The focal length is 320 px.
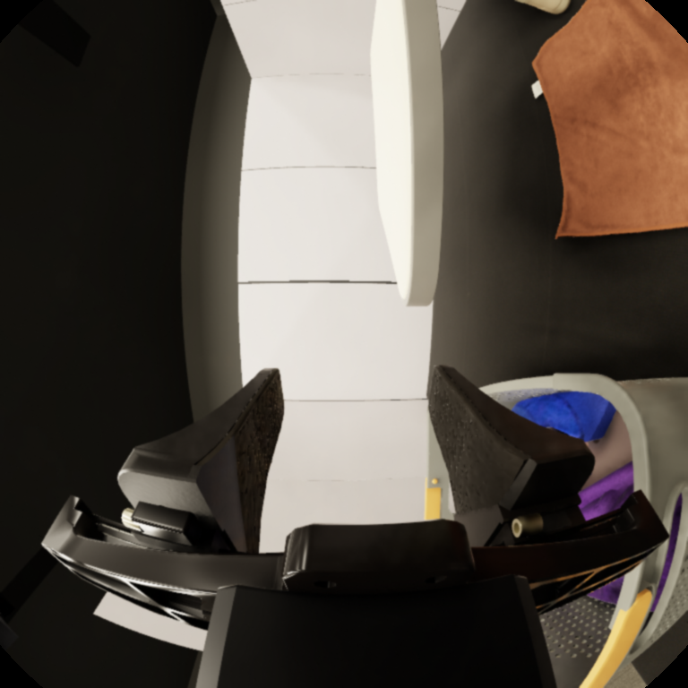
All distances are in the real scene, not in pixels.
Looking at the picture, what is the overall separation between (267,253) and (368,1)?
2.839 ft

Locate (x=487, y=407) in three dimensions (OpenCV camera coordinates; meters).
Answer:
(0.042, 0.019, 0.085)

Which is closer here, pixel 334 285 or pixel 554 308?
pixel 554 308

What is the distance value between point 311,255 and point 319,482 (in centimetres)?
69.1

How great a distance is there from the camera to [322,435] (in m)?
0.816

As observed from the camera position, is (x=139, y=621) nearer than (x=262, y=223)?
Yes

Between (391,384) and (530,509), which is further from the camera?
(391,384)

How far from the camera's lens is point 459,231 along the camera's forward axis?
2.504 feet

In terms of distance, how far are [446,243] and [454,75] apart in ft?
1.704

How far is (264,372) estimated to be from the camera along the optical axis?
0.114 m

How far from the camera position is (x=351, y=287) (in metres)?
1.014

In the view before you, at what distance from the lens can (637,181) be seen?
0.205 m

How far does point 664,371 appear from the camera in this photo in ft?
0.656

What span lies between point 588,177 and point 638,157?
0.094m

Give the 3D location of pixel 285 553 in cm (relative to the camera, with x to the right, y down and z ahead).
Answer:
(-0.7, 2.3, 2.9)

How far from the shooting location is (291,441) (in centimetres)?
78.0

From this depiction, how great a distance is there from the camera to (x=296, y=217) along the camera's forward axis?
96.5 cm
